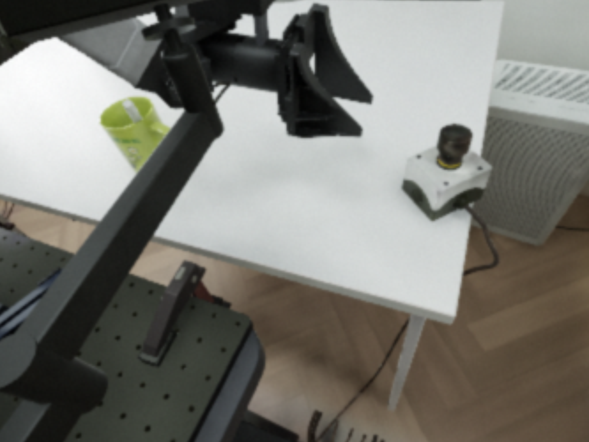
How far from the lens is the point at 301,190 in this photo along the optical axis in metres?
0.545

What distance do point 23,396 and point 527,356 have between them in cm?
119.8

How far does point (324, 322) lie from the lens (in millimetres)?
1160

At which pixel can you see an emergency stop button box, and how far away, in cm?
(439, 168), 45.2 cm

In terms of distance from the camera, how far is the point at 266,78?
418 mm

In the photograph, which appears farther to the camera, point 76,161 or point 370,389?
point 370,389

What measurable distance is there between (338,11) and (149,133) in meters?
0.610

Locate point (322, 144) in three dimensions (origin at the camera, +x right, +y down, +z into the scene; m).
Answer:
(0.050, -0.125, 0.605)

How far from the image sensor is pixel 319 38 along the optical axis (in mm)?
432

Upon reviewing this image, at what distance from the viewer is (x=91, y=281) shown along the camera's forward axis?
196mm

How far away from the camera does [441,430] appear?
916 mm

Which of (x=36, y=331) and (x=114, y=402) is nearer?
(x=36, y=331)

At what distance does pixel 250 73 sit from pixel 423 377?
957 millimetres

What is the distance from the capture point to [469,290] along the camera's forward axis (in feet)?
3.779

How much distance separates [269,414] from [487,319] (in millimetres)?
722

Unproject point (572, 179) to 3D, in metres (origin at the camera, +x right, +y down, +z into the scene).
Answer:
(0.775, -0.111, 0.977)

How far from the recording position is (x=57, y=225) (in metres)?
1.648
